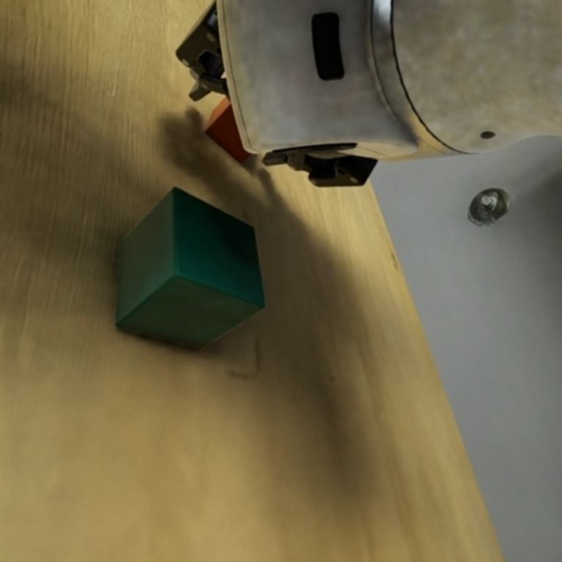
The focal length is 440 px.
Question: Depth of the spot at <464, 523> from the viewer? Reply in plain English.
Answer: Roughly 34.3 cm.

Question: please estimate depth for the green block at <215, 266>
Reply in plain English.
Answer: Somewhere near 19.3 cm.

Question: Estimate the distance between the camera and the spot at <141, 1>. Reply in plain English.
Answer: It's about 37.7 cm away.

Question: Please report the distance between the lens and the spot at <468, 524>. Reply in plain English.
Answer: 34.7 cm, roughly.

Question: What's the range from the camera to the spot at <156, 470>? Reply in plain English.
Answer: Close to 18.2 cm.

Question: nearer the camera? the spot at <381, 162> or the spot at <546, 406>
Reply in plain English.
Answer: The spot at <546, 406> sits closer.

